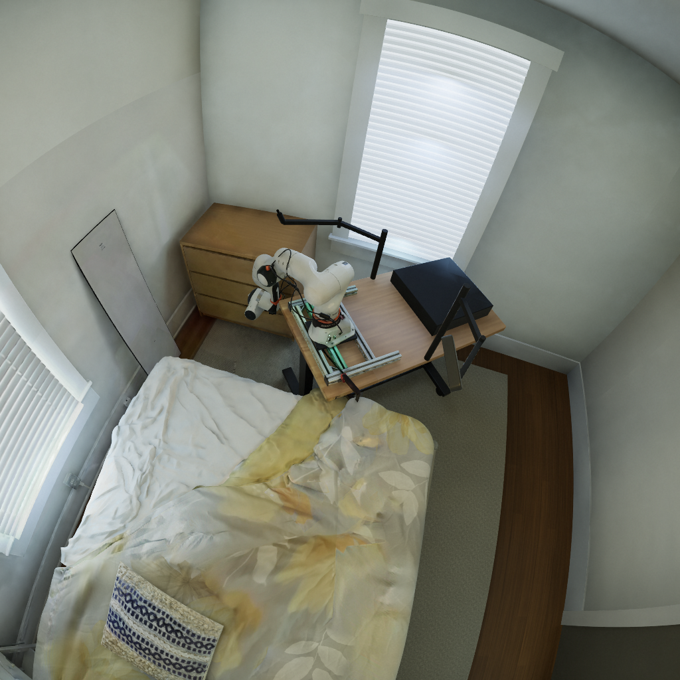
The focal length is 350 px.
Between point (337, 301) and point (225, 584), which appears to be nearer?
point (225, 584)

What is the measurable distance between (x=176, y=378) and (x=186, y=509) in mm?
656

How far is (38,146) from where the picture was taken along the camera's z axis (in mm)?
868

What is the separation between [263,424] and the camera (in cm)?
153.1

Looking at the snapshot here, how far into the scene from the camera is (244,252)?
2.048m

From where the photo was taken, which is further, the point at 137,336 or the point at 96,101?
the point at 137,336

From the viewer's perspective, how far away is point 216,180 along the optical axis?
2.276 meters

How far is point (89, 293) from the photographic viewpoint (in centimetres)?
150.0

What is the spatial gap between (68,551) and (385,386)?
7.300 ft

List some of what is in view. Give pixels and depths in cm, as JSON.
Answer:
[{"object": "dresser drawer", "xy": [228, 267], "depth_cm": 216.1}, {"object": "light grey board", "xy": [97, 250], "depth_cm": 145.0}]

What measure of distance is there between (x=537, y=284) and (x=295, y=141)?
1896mm

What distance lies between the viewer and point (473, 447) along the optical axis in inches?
91.71

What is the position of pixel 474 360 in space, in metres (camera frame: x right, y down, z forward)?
(1.115, 0.173, 2.790)

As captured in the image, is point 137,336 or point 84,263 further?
point 137,336

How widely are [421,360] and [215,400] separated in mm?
1012

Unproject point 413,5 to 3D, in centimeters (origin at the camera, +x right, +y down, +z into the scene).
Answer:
(34.2, -156.0, 110.1)

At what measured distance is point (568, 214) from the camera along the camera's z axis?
1754mm

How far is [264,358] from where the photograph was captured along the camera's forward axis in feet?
8.407
